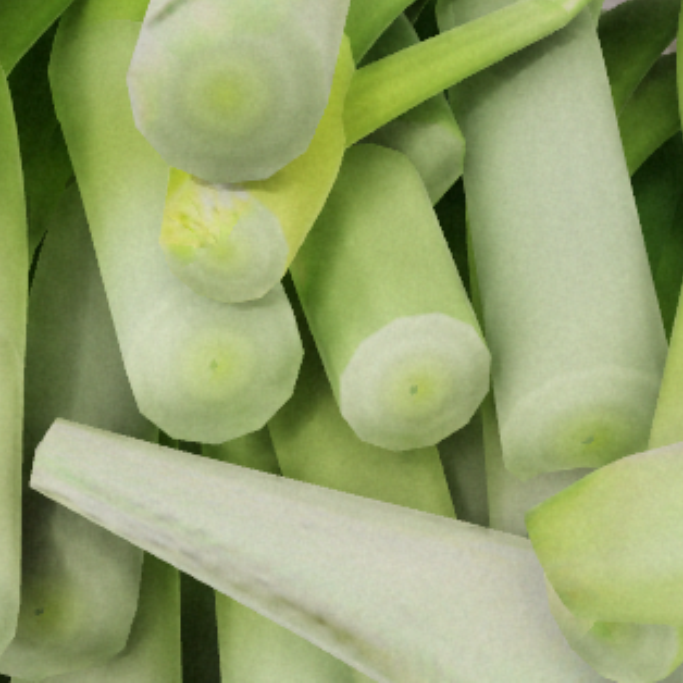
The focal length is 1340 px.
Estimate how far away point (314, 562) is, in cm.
16.2
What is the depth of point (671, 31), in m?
0.300
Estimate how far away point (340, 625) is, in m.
0.159
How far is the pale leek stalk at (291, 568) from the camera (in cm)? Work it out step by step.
Real size: about 6.1 cm
Edge pixels: (76, 513), (565, 638)
Size in the image = sqrt((565 - 76)^2 + (638 - 513)^2) = 505 px
Distance = focal length * real size / size in the image = 1340 * 6.1 / 505 = 16.2 cm
